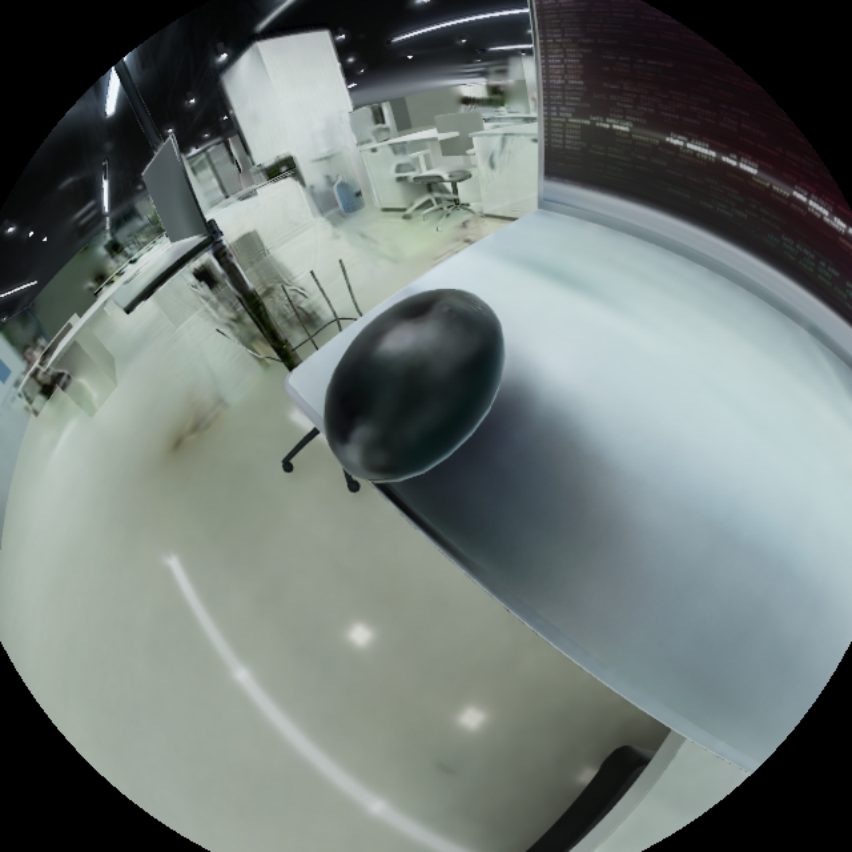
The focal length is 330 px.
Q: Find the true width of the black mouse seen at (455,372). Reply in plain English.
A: About 0.048 meters.
